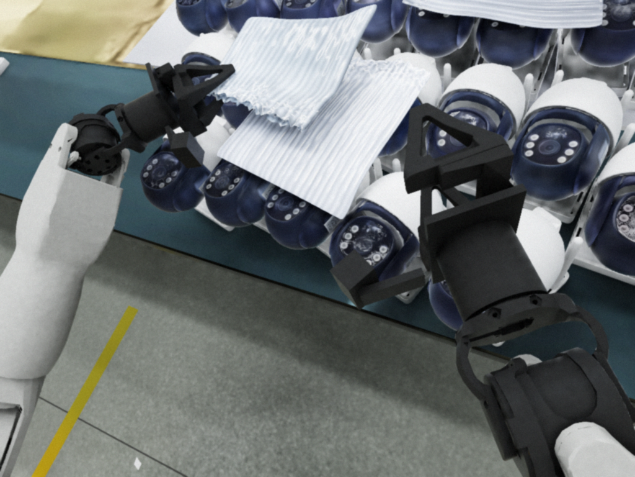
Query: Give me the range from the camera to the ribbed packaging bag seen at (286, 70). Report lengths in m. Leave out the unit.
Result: 0.585
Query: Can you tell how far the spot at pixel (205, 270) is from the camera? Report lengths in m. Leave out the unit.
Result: 1.752
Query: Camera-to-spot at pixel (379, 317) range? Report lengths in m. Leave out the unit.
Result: 0.689
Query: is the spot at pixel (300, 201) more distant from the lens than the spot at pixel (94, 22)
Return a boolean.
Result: False
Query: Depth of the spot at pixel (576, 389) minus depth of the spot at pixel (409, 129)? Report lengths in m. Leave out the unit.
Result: -0.082
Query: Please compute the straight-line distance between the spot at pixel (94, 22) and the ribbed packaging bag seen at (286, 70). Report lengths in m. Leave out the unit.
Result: 0.945
